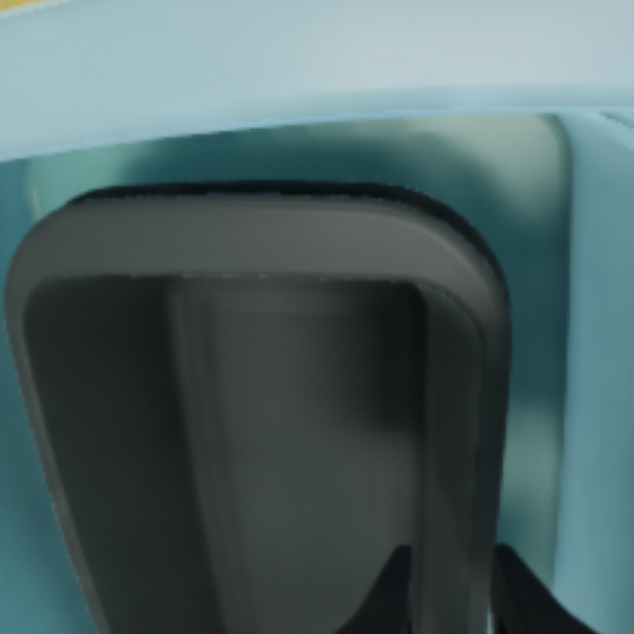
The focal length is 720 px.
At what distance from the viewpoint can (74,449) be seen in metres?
0.203

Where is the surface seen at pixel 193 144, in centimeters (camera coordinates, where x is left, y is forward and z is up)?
(4.0, 22.4, 5.4)

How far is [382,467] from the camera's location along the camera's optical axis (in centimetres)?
24.1

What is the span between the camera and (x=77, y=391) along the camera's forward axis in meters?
0.201

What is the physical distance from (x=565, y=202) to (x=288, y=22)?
0.179 metres

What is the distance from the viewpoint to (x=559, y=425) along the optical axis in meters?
0.237

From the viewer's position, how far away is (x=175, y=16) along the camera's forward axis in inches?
1.85

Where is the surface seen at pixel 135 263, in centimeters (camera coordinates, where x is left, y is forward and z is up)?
(4.2, 16.5, 1.2)

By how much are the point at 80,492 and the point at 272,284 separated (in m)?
0.086

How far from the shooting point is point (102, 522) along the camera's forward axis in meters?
0.216

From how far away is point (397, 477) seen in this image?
0.795 ft

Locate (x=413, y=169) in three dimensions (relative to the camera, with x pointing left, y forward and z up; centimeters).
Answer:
(-2.8, 21.4, 4.5)

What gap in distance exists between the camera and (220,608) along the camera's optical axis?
284 mm

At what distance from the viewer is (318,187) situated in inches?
6.37
